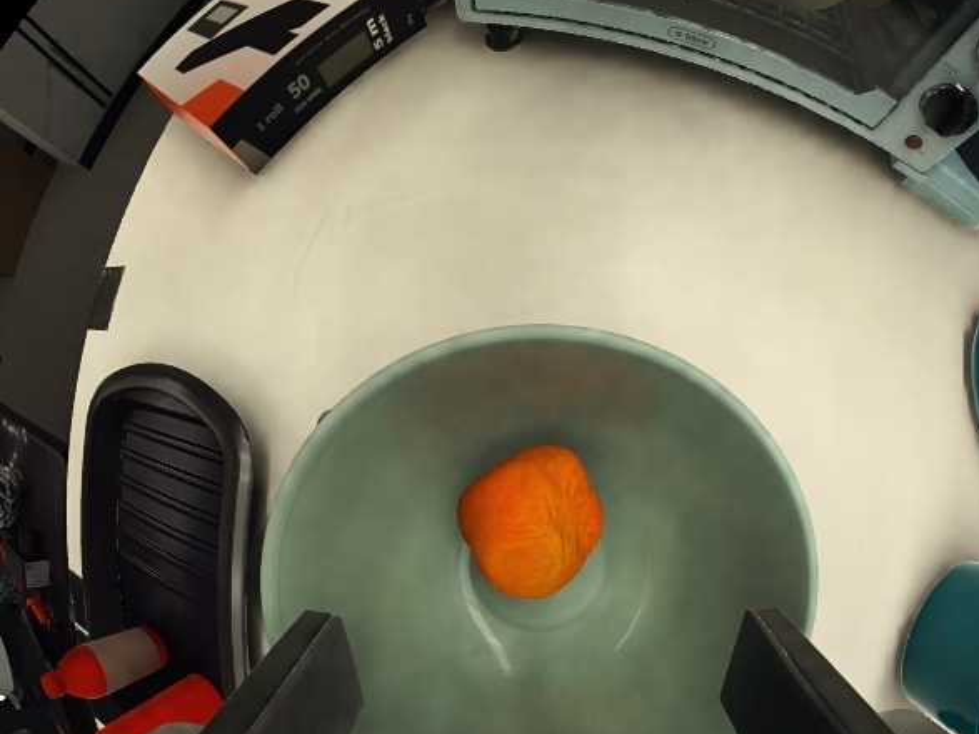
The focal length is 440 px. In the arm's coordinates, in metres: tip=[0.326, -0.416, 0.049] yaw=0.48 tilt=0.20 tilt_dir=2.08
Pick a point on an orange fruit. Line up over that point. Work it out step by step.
Orange fruit: pixel (532, 499)
Going straight down, the gripper lands at: (537, 563)
Error right in the image: about -0.002 m
Error up in the image: about 0.022 m
Image right, in the arm's axes = (cos(yaw), sin(yaw)) = (cos(0.48), sin(0.48)) = (0.887, 0.462)
Image up, in the arm's axes = (-sin(yaw), cos(yaw)) = (-0.462, 0.887)
Move = error right * image right + error up * image up = -0.002 * (0.887, 0.462) + 0.022 * (-0.462, 0.887) = (-0.012, 0.019) m
Goal = tip + move = (0.326, -0.416) + (-0.012, 0.019) = (0.314, -0.397) m
Length of the move = sqrt((-0.012)^2 + 0.019^2) = 0.022 m
Already lined up (within 0.02 m)? 0.022 >= 0.02, so no
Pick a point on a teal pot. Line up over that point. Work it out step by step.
Teal pot: pixel (964, 626)
Going straight down, the gripper lands at: (537, 563)
Error right in the image: about 0.240 m
Error up in the image: about -0.072 m
Image right, in the arm's axes = (cos(yaw), sin(yaw)) = (cos(0.48), sin(0.48)) = (0.887, 0.462)
Image up, in the arm's axes = (-sin(yaw), cos(yaw)) = (-0.462, 0.887)
Move = error right * image right + error up * image up = 0.240 * (0.887, 0.462) + (-0.072) * (-0.462, 0.887) = (0.246, 0.047) m
Goal = tip + move = (0.326, -0.416) + (0.246, 0.047) = (0.572, -0.369) m
Length of the move = sqrt(0.246^2 + 0.047^2) = 0.250 m
Already lined up (within 0.02 m)? 0.250 >= 0.02, so no
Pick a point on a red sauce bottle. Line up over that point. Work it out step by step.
Red sauce bottle: pixel (132, 664)
Going straight down, the gripper lands at: (537, 563)
Error right in the image: about -0.237 m
Error up in the image: about -0.099 m
Image right, in the arm's axes = (cos(yaw), sin(yaw)) = (cos(0.48), sin(0.48)) = (0.887, 0.462)
Image up, in the arm's axes = (-sin(yaw), cos(yaw)) = (-0.462, 0.887)
Move = error right * image right + error up * image up = -0.237 * (0.887, 0.462) + (-0.099) * (-0.462, 0.887) = (-0.164, -0.197) m
Goal = tip + move = (0.326, -0.416) + (-0.164, -0.197) = (0.162, -0.613) m
Length of the move = sqrt((-0.164)^2 + (-0.197)^2) = 0.256 m
Already lined up (within 0.02 m)? 0.256 >= 0.02, so no
